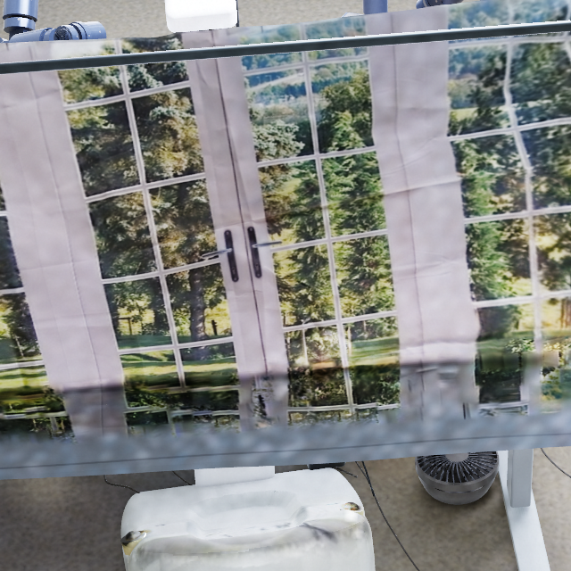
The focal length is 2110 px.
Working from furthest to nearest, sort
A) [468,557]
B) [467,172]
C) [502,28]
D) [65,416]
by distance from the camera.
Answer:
1. [468,557]
2. [65,416]
3. [467,172]
4. [502,28]

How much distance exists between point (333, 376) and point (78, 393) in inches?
20.80

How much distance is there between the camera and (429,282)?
4260mm

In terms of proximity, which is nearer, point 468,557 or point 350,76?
point 350,76

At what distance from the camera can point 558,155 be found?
4096 millimetres

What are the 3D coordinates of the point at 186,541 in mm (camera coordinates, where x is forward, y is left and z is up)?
(4762, 224, -576)

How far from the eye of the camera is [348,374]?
437.6 cm

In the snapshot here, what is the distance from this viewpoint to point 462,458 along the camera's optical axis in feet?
17.098

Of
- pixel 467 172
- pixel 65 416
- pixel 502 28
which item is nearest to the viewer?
pixel 502 28

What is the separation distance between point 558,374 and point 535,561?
0.795m

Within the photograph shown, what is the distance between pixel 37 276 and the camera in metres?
4.144

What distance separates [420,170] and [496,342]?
1.449 feet

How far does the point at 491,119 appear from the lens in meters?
4.044

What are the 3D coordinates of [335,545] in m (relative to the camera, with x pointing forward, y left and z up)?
(4.756, -0.113, -0.585)

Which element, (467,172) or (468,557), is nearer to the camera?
(467,172)

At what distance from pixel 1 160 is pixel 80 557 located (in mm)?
1492

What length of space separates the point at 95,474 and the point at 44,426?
179 mm

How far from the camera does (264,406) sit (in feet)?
14.471

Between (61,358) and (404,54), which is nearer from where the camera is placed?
(404,54)

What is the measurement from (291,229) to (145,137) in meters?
0.363

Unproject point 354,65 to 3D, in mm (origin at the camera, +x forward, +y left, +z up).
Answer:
(3950, -129, 411)

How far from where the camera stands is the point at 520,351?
435.3 cm

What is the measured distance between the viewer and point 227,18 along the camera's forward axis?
16.636ft
